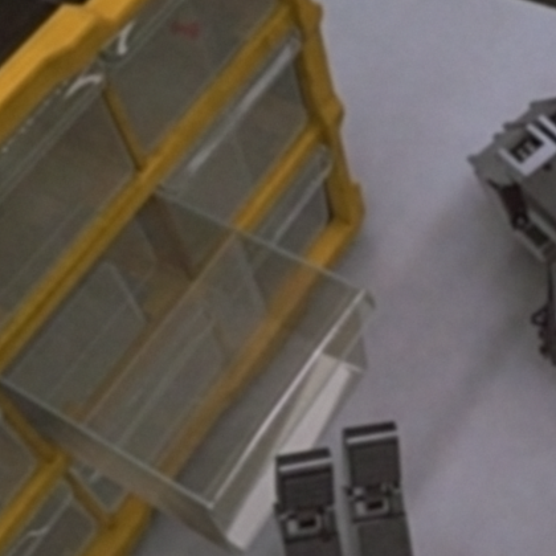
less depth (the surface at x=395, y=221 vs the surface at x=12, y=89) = The surface at x=12, y=89.
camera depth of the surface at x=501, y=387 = 66.1 centimetres.
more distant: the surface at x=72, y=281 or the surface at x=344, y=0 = The surface at x=344, y=0.
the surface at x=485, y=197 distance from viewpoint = 73.7 centimetres.
